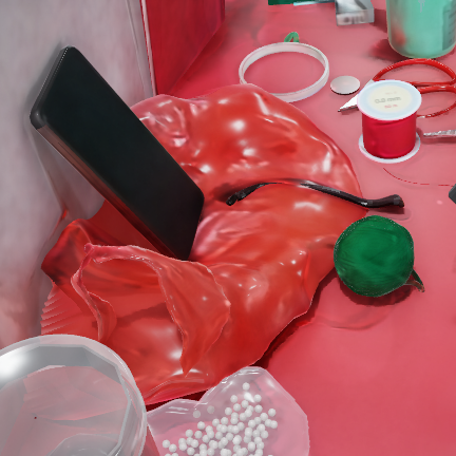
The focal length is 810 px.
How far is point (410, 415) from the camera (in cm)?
50.5
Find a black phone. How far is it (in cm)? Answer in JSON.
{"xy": [173, 209], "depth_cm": 60.3}
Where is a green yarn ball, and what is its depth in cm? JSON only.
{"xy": [381, 253], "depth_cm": 53.9}
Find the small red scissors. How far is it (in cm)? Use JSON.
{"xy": [449, 84], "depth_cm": 72.3}
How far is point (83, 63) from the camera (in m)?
0.556
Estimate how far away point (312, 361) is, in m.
0.537
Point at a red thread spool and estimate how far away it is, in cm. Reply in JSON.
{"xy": [396, 136], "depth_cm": 64.9}
